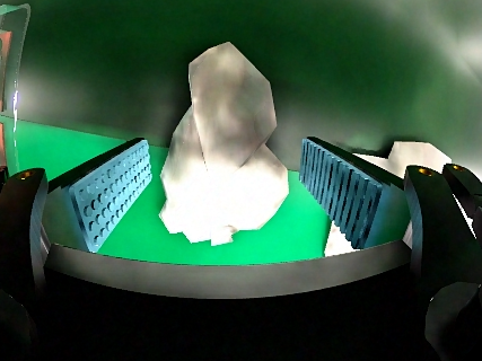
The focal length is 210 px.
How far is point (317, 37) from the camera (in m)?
0.113
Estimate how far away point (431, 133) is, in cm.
13.2
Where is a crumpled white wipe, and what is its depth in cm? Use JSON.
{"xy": [233, 102], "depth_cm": 9.6}
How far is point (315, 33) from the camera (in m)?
0.112
